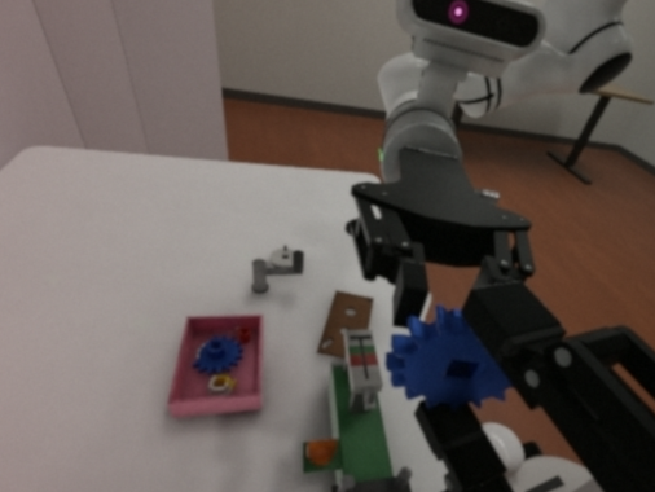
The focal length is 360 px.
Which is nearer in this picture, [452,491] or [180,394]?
[452,491]

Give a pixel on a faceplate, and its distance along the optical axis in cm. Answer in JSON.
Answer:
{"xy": [357, 321], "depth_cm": 43.4}

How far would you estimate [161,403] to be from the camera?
1.133 ft

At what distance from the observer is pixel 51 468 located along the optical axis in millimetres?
300

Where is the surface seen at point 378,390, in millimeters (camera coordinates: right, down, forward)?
(43, 117, 274)

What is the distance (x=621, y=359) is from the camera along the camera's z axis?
61 millimetres

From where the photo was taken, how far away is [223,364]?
0.368m

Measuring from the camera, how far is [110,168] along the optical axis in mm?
678

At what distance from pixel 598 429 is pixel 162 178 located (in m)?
0.704

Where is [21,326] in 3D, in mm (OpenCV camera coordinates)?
(-289, 85, 409)

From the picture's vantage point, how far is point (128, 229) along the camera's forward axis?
1.809 ft

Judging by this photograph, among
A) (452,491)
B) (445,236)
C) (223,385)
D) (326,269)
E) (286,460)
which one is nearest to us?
(452,491)

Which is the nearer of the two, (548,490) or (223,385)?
(223,385)

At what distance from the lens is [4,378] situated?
1.186ft

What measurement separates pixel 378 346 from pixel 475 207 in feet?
0.907

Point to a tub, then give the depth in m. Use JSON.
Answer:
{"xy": [190, 390], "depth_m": 0.351}

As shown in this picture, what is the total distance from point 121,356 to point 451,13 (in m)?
0.402

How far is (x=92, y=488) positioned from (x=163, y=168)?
0.521 m

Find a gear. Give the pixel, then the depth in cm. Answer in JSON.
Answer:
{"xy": [215, 350], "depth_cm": 36.7}

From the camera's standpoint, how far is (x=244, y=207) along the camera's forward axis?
62.6 centimetres
